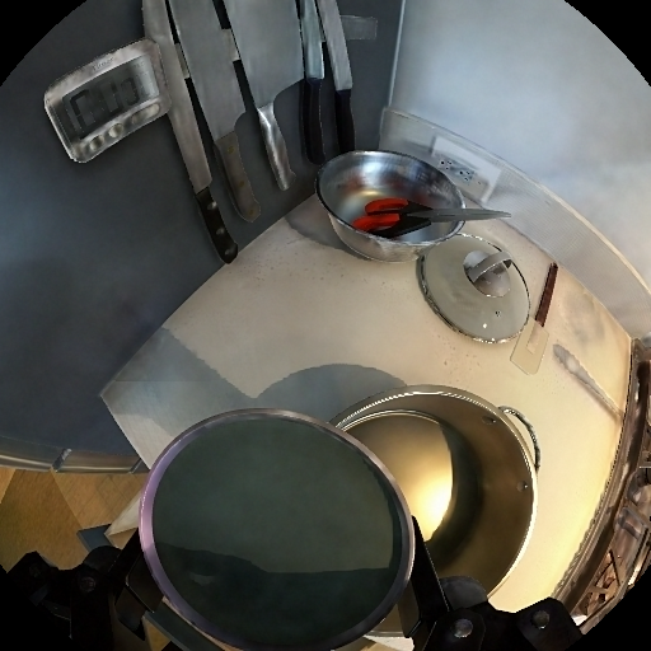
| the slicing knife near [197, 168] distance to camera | 0.206 m |
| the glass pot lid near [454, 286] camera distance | 0.316 m |
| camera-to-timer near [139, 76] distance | 0.095 m |
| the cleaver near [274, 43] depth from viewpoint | 0.158 m |
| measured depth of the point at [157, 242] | 0.239 m |
